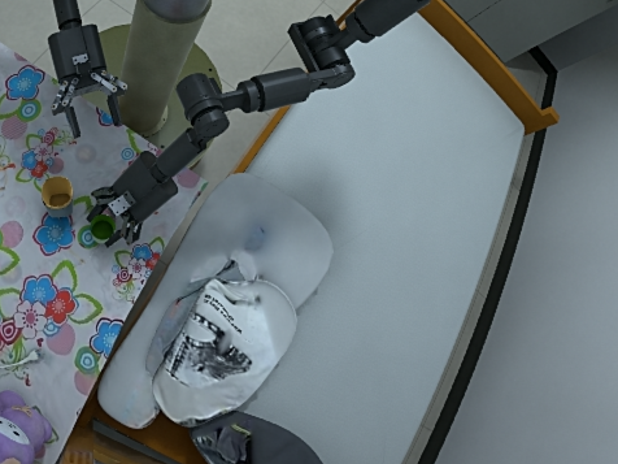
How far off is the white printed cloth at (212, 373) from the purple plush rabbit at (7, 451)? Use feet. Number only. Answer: 1.8
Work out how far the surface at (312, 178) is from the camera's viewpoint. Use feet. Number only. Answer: 4.5
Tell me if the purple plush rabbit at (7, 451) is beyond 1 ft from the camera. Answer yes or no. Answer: yes
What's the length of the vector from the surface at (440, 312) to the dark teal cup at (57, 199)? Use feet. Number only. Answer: 4.1
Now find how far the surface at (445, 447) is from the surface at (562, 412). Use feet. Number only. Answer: 2.1
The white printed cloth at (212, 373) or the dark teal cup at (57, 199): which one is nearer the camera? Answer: dark teal cup
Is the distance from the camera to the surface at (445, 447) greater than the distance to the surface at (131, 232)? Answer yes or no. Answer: yes
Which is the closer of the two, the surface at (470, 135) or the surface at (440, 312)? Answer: surface at (440, 312)
